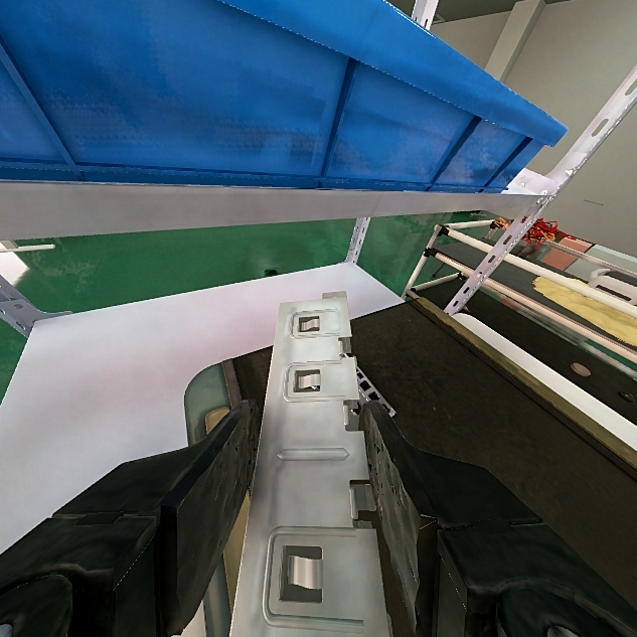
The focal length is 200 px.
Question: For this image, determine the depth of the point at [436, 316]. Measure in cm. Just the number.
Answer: 49.8

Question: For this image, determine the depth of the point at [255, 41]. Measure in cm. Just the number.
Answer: 7.8

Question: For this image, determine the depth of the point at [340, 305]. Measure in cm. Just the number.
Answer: 8.4

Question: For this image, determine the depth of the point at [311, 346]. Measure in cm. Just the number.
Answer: 7.4

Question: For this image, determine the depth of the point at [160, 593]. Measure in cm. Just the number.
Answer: 2.7

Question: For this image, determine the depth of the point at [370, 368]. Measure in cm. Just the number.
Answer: 35.5

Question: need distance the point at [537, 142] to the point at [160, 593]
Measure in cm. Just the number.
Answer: 41.9

